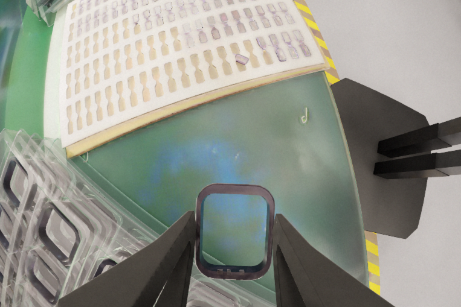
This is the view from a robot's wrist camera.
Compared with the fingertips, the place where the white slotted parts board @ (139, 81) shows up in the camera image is higher.
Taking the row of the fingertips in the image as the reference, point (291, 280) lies below it.
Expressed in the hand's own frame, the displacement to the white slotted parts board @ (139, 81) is 10.5 centimeters to the left, 4.5 centimeters up and 15.2 centimeters forward.
